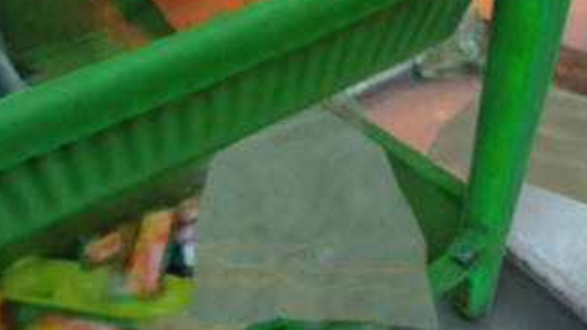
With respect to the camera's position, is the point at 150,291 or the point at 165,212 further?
the point at 165,212

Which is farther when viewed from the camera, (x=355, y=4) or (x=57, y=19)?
(x=57, y=19)

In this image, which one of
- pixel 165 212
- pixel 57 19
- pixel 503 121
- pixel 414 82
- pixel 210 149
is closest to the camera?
pixel 210 149

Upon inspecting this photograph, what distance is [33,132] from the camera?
0.06 metres

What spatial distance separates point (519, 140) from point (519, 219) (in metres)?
0.14

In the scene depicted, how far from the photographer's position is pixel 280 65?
9.9 cm

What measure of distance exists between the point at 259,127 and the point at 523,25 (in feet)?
0.28

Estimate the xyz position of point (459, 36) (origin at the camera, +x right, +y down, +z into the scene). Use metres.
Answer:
(0.149, -0.120, 0.392)

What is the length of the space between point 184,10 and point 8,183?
0.332ft

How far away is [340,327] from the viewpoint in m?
0.18

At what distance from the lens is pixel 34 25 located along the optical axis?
198mm

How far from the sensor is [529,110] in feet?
0.49

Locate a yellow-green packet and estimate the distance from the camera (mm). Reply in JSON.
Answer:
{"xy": [102, 281], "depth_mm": 232}

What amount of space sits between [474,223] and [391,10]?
12.1 cm

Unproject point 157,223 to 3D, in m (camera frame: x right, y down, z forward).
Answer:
(-0.095, 0.040, 0.260)

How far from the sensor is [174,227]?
0.27 m

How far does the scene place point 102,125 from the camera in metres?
0.07

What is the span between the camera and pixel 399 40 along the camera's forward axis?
0.405 feet
